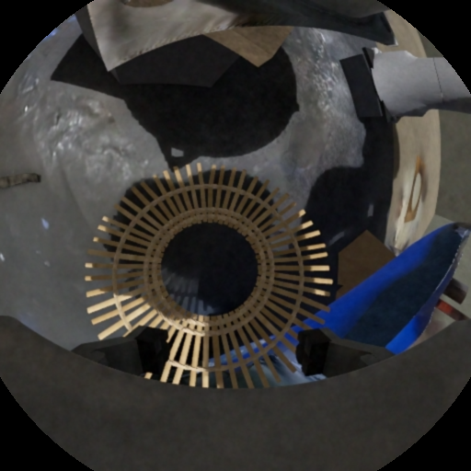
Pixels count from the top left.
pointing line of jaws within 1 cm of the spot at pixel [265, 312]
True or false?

false

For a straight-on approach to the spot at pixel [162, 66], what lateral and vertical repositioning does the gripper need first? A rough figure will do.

left by 7 cm and up by 22 cm

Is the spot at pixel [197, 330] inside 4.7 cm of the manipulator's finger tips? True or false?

false

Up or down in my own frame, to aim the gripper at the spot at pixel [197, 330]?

down

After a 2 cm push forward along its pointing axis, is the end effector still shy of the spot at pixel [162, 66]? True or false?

true

